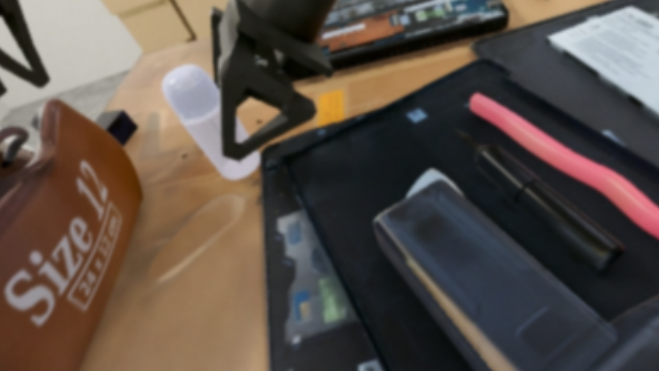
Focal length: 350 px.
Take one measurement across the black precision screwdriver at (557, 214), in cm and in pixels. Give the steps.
Actual span ≈ 12.0 cm
Edges: (464, 132), (612, 262)
Span in the image = sqrt((612 - 464)^2 + (262 - 132)^2) = 197 px
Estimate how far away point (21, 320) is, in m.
0.20
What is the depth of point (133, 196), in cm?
32.4
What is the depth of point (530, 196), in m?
0.20
